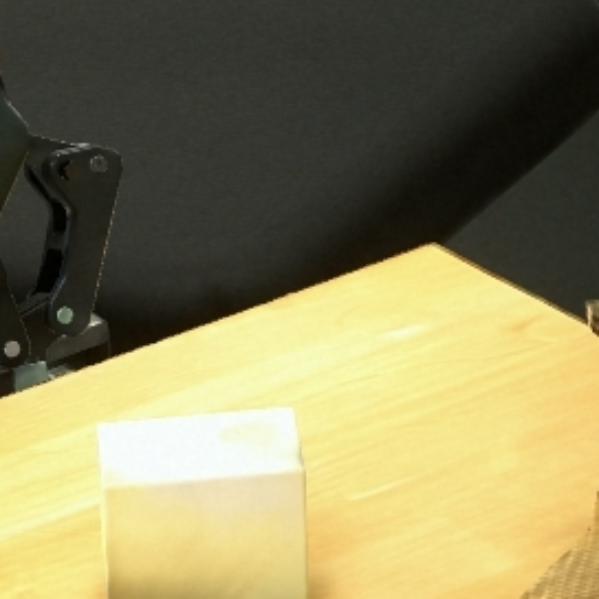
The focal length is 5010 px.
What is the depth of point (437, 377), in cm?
145.5
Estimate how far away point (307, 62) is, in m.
2.576
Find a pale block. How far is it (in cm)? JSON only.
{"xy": [243, 483], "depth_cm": 131.2}
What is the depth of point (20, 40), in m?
2.634
